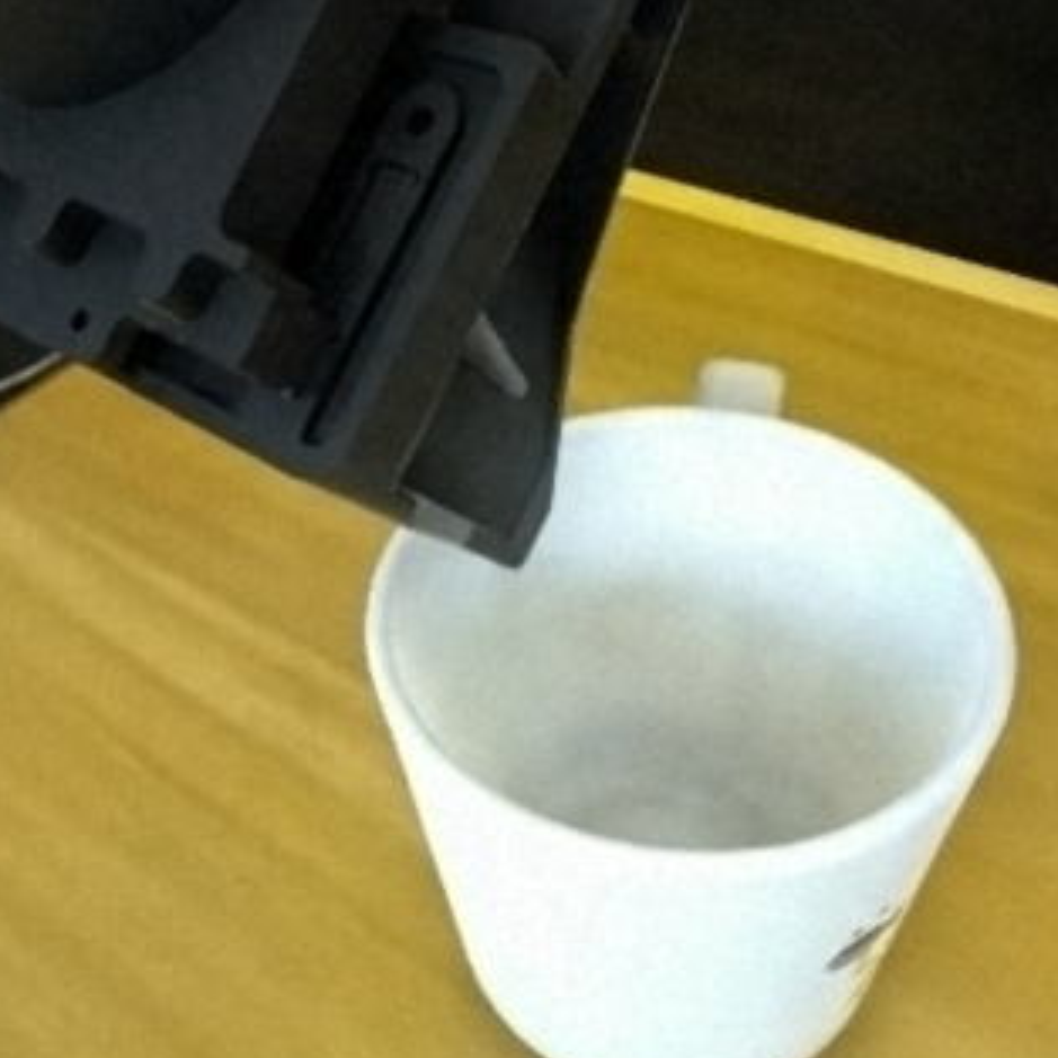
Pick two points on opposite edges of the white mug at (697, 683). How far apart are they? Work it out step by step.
Physical size ≈ 10.9 cm
Edges: (585, 416), (841, 1027)
Size in pixels = √((841 - 585)² + (1027 - 416)²) = 662 px
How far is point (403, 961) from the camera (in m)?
0.261
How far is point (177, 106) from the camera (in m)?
0.135
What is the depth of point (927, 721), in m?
0.217
